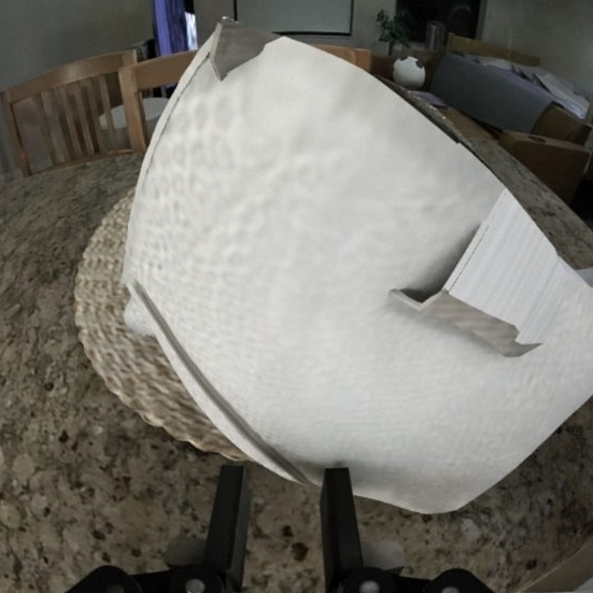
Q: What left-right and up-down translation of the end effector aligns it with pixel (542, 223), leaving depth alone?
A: 11.0 inches right, 2.2 inches up
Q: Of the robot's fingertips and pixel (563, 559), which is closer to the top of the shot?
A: The robot's fingertips
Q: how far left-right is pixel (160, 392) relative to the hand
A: 2.8 inches left
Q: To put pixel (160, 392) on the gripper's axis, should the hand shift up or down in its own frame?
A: Down
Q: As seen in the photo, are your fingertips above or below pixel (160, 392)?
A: Below
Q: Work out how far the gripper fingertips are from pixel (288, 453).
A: Approx. 0.4 inches
